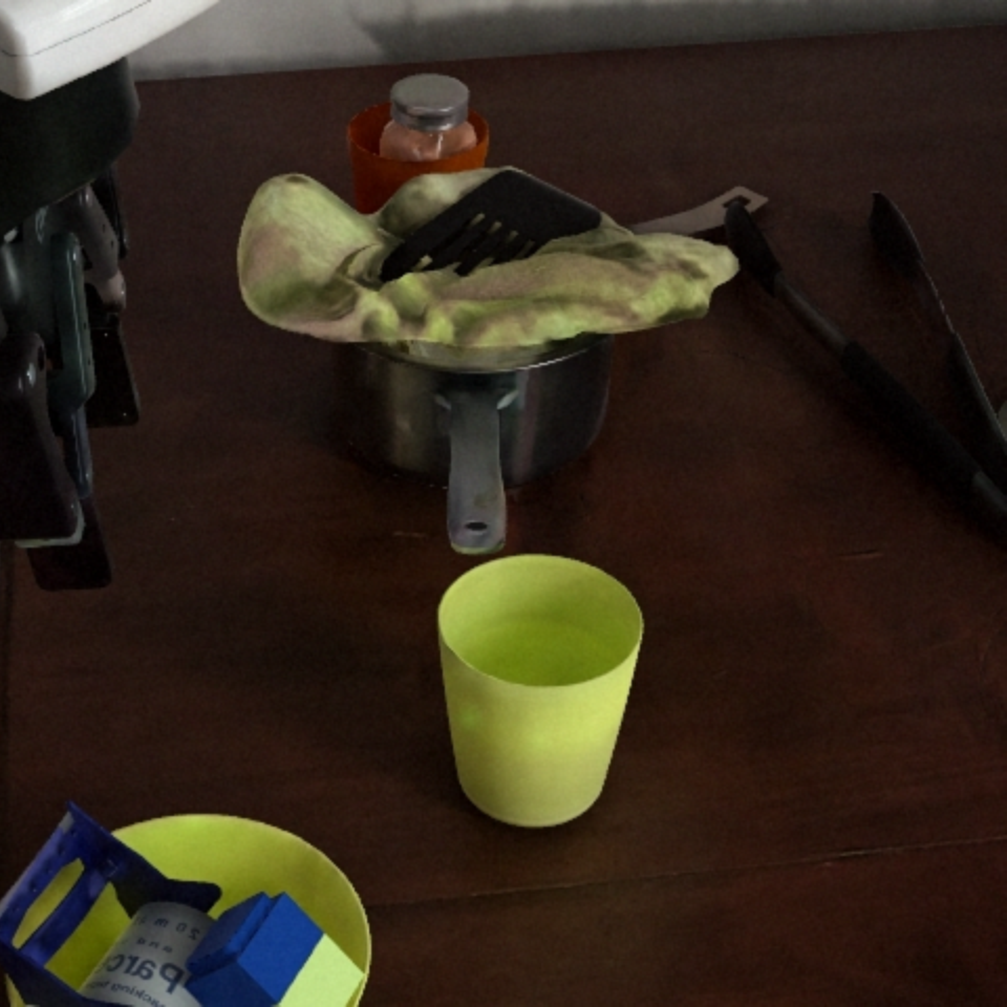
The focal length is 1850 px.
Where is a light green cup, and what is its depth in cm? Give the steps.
Position in the image: (510, 615)
Opposite edges: (539, 553), (539, 826)
Size in pixels = 826 - 553 = 273 px
Physical size ~ 10.4 cm
Depth = focal length * physical size / size in pixels = 1850 * 10.4 / 273 = 70.5 cm
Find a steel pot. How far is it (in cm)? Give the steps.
Position in the image: (418, 418)
Opposite edges: (356, 450), (595, 440)
Size in pixels = sqrt((595 - 356)**2 + (450 - 440)**2) = 239 px
Physical size ~ 11.6 cm
Depth = focal length * physical size / size in pixels = 1850 * 11.6 / 239 = 89.8 cm
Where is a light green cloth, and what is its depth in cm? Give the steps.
Position in the image: (582, 290)
Opposite edges: (239, 273), (734, 255)
Size in pixels = sqrt((734 - 239)**2 + (273 - 255)**2) = 495 px
Physical size ~ 22.6 cm
Depth = focal length * physical size / size in pixels = 1850 * 22.6 / 495 = 84.5 cm
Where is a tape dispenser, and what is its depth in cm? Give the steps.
Position in the image: (139, 974)
Opposite edges: (13, 883), (184, 981)
Size in pixels = sqrt((184 - 13)**2 + (981 - 883)**2) = 197 px
Physical size ~ 6.3 cm
Depth = focal length * physical size / size in pixels = 1850 * 6.3 / 197 = 59.2 cm
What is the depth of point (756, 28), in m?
1.32
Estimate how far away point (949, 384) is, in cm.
94.9
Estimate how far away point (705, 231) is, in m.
1.05
